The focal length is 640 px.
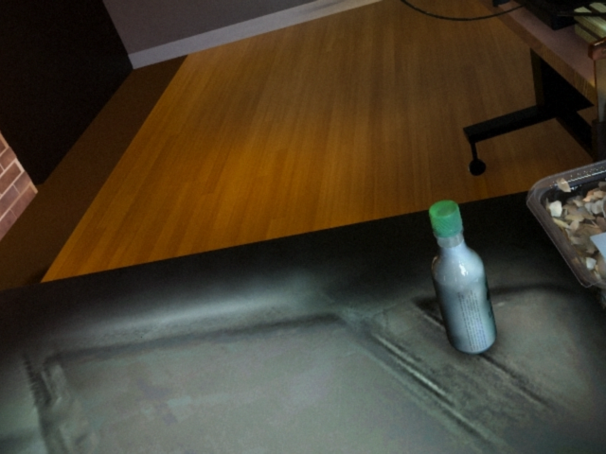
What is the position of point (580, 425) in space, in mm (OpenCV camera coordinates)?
(230, 164, 532)

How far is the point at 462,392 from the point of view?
1.941 ft

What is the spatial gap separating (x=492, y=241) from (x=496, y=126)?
1382mm

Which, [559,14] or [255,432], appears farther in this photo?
[559,14]

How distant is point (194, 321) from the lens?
791 mm

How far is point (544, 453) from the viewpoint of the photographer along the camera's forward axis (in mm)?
522

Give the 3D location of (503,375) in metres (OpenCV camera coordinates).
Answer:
(0.185, 0.137, 0.593)

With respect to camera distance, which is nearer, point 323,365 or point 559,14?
point 323,365

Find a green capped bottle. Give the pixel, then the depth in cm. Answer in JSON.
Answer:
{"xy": [464, 334], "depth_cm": 60.2}

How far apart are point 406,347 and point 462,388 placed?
0.08 metres

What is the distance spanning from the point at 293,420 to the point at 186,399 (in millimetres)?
134

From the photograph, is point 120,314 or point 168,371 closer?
point 168,371

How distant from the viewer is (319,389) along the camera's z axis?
25.39 inches

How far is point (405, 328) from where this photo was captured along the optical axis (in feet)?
2.21

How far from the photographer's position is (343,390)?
0.64m

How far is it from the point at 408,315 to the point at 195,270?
32.5 centimetres

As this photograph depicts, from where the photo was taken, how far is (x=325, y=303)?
744mm

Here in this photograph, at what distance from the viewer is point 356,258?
2.596ft
